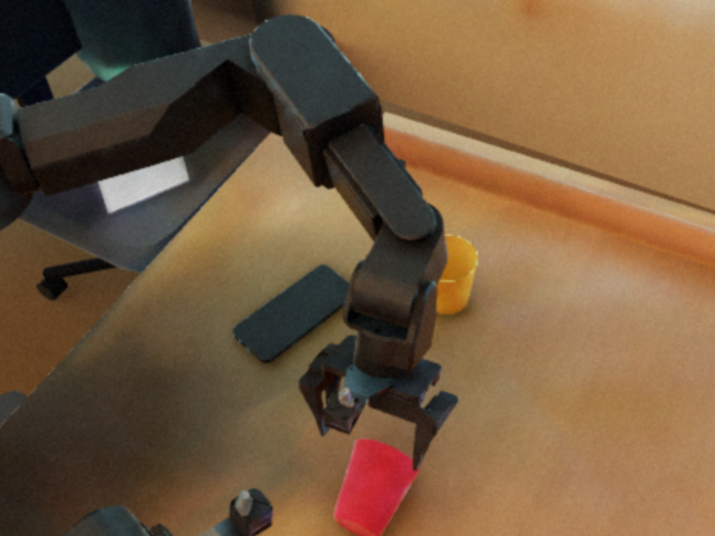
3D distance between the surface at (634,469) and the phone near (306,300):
45.2 cm
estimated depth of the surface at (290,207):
133.7 cm
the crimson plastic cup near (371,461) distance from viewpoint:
98.7 cm
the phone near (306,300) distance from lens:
121.2 cm
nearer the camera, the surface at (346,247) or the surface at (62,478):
The surface at (62,478)
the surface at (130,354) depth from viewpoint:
118.7 cm
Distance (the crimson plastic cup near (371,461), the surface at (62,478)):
36.3 cm
